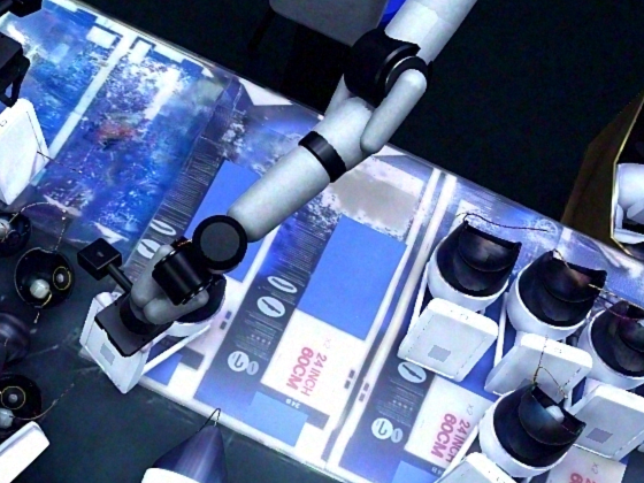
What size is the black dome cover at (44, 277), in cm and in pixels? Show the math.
Actual size ≈ 8.9 cm
Edges: (44, 247), (44, 309)
Size in pixels = 309 − 247 = 62 px
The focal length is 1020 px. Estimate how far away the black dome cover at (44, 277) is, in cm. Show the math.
Distance from the camera = focal length × actual size ÷ size in pixels = 1020 × 8.9 ÷ 62 = 146.4 cm
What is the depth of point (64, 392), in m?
1.39
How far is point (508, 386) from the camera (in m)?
1.47
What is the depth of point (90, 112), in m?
1.60
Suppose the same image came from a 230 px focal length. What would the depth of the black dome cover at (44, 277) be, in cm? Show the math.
Distance from the camera = focal length × actual size ÷ size in pixels = 230 × 8.9 ÷ 62 = 33.0 cm
